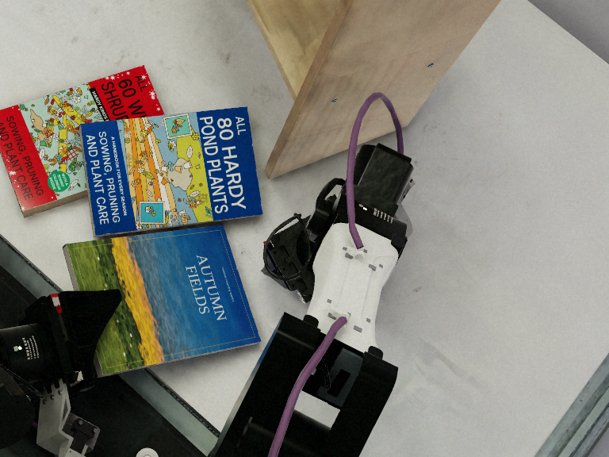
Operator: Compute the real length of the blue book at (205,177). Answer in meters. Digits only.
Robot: 0.201
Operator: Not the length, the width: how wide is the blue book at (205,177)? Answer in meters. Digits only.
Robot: 0.131
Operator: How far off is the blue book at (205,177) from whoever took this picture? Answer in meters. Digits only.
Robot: 1.166
